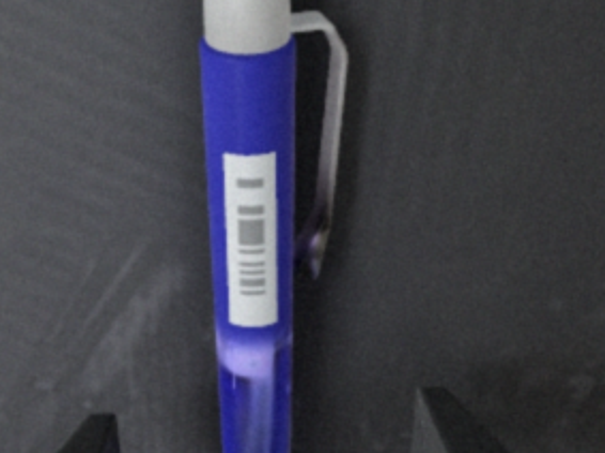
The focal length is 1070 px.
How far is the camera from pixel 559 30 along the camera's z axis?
103 millimetres

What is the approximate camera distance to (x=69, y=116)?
0.344ft

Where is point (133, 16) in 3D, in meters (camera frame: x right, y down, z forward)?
(-0.016, -0.020, 0.100)

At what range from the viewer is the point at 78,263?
115 millimetres

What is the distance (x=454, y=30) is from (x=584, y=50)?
0.013m

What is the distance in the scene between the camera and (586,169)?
0.111 meters

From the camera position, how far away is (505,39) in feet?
0.337

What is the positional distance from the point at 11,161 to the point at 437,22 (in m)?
0.044

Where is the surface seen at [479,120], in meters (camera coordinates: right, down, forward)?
(0.018, -0.011, 0.107)

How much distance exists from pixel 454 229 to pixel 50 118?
0.044 metres

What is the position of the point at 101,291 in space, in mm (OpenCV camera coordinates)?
(-22, 7, 117)

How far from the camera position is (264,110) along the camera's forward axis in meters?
0.097

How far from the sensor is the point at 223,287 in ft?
0.356

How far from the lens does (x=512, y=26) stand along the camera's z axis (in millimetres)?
102

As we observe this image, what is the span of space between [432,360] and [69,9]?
57 millimetres

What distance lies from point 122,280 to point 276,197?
24 mm

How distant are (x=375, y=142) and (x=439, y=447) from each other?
3.1 cm

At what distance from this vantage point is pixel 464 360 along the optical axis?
0.124 meters
